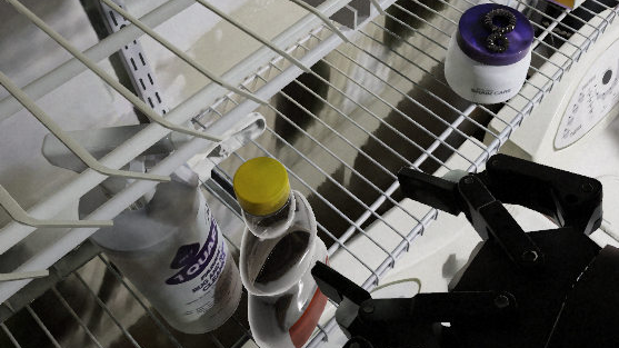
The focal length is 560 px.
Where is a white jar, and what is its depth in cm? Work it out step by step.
Pixel: (497, 85)
Edge pixels: (444, 62), (524, 79)
Apparent span = √((524 − 444)² + (79 − 62)²) = 82 px
Physical span ≈ 9.8 cm
Distance from the camera = focal length × physical span / apparent span = 560 × 9.8 / 82 = 66.9 cm
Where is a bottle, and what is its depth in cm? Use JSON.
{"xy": [298, 304], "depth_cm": 45.0}
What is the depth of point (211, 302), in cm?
48.1
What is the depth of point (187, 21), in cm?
62.8
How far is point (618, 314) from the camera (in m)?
0.191
